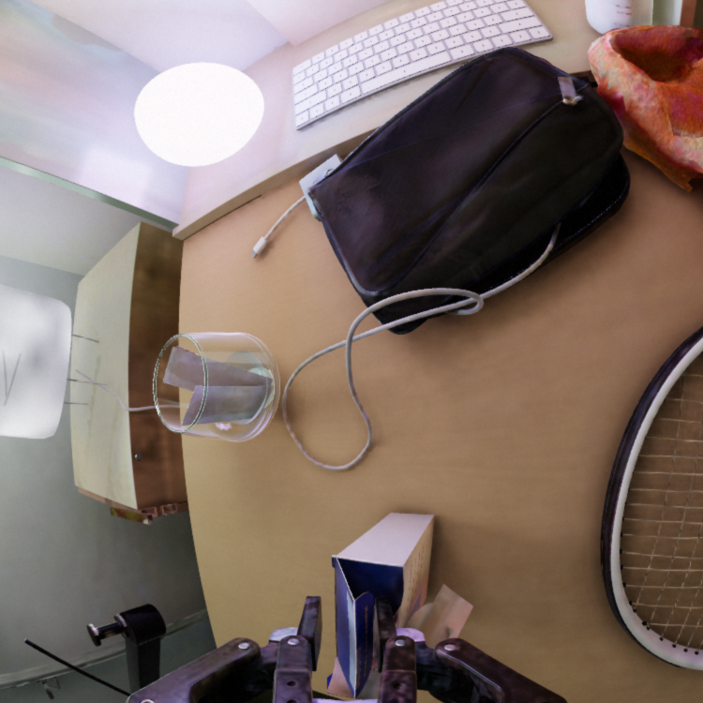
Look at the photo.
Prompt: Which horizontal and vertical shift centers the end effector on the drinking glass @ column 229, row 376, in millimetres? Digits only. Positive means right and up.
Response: (-89, 126)

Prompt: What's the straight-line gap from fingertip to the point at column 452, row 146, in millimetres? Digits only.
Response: 286

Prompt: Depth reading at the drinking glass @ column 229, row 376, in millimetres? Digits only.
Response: 257

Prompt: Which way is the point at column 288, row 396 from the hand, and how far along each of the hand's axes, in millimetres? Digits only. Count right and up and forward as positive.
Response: (-57, 114, 159)

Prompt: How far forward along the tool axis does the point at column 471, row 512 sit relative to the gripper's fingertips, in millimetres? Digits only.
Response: 80

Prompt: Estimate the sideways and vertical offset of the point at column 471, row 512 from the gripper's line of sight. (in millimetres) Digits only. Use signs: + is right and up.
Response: (87, 28)

